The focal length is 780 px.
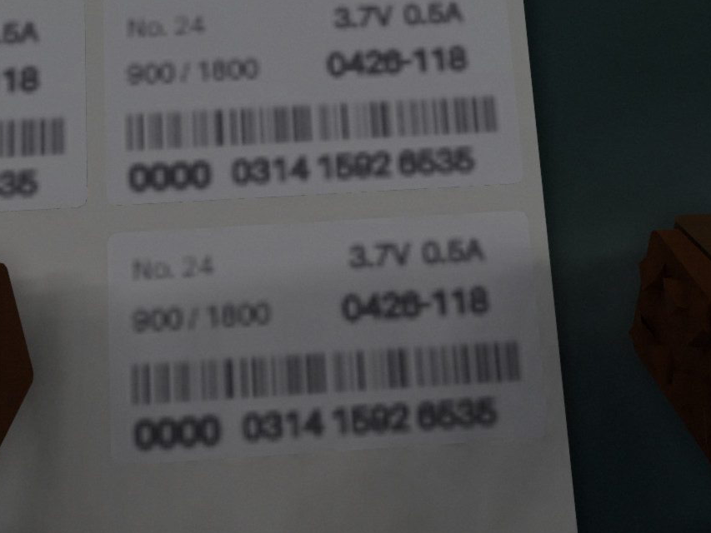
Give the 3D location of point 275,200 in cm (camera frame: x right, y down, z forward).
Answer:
(-0.9, -0.7, 8.3)

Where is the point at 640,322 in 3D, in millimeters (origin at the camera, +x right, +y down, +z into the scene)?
(25, 5, 69)

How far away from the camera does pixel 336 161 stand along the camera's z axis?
3.31 inches

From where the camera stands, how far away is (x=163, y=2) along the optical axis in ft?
0.281

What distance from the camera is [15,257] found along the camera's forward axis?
0.081 metres

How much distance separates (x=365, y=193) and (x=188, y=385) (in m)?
0.027

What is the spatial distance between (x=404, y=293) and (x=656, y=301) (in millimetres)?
26

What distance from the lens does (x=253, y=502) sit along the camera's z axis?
79 mm

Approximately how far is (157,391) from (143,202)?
20mm

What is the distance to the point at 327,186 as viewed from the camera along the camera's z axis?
0.084 meters

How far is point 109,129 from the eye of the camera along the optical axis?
83 millimetres

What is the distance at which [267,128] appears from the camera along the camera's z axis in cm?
8.4

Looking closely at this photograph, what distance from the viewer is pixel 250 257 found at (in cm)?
8.2

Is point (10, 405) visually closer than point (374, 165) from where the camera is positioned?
Yes

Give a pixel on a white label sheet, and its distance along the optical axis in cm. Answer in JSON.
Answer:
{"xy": [373, 524], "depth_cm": 8.0}

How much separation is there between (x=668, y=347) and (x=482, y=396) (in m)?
0.022

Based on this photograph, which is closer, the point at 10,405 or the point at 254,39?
the point at 10,405
